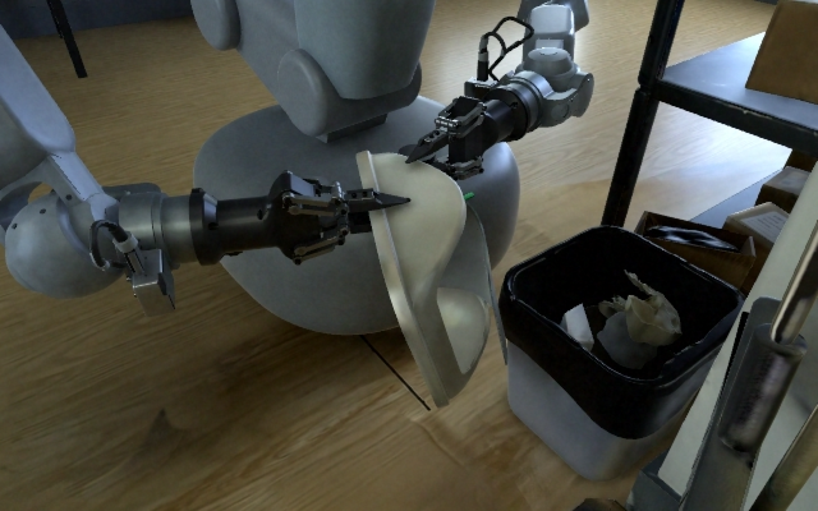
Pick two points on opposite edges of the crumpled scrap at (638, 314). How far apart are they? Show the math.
Real size ≈ 10.3 cm
Endpoints: (603, 344), (663, 294)
Apparent size = √((663 - 603)² + (344 - 294)²) = 78 px
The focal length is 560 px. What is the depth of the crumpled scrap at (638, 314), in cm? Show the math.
Depth = focal length · real size / apparent size = 560 · 10.3 / 78 = 73.9 cm
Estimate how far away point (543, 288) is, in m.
0.807
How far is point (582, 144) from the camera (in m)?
1.580
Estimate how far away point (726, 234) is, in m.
0.854
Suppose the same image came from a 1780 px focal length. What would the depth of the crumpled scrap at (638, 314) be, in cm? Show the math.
Depth = focal length · real size / apparent size = 1780 · 10.3 / 78 = 235.1 cm
